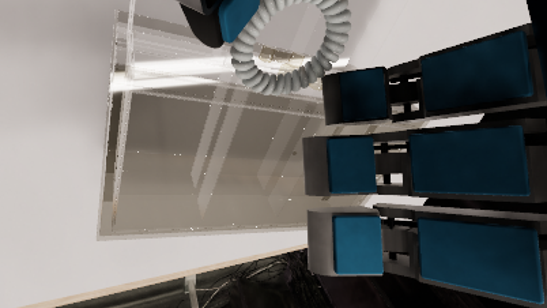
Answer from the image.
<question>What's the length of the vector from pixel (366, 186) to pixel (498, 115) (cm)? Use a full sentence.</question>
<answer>From pixel (366, 186) to pixel (498, 115) it is 152 cm.</answer>
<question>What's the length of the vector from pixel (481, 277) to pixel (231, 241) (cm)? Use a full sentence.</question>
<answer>From pixel (481, 277) to pixel (231, 241) it is 37 cm.</answer>
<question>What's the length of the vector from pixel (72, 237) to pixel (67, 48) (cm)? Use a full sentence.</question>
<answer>From pixel (72, 237) to pixel (67, 48) it is 23 cm.</answer>
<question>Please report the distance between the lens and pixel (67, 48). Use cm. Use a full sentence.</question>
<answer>The image puts pixel (67, 48) at a depth of 19 cm.</answer>
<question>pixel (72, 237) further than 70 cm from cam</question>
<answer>no</answer>
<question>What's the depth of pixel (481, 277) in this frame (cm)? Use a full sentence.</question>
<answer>From the viewpoint of this photo, pixel (481, 277) is 11 cm away.</answer>
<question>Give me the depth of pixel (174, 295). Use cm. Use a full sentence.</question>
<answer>Pixel (174, 295) sits 175 cm from the camera.</answer>
